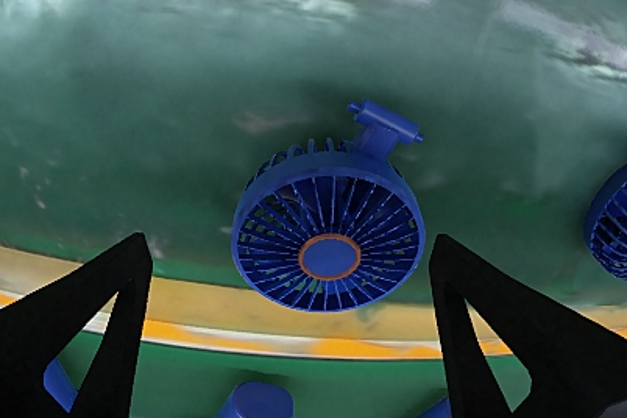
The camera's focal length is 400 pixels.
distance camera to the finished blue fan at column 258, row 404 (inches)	9.2
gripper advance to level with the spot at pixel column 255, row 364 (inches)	2.1
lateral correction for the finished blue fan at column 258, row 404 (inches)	1.1 to the left
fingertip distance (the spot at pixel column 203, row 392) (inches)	8.8
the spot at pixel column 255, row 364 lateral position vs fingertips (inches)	1.2 to the left
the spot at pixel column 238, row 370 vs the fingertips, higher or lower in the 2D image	lower
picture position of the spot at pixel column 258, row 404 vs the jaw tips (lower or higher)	lower
